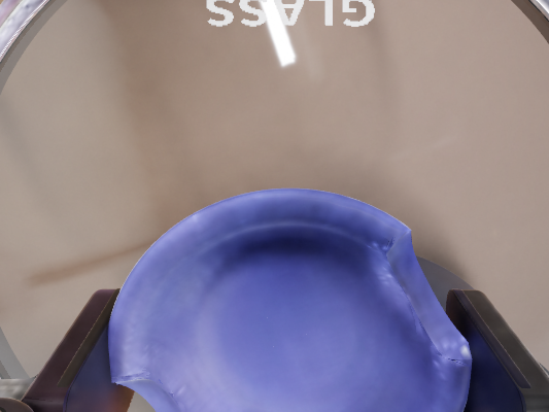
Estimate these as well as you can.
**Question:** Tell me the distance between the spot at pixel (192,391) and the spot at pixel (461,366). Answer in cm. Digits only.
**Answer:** 4.9

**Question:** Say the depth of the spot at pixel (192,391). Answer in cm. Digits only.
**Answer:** 11.0

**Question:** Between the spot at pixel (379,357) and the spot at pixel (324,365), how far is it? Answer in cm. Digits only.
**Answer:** 1.0

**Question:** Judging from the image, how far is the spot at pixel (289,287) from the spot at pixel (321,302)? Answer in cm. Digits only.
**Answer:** 0.7

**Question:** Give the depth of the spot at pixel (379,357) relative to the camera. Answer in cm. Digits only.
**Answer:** 11.0

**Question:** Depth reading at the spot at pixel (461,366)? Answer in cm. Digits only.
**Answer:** 9.8

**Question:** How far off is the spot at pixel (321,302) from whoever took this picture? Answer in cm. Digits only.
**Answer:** 10.9

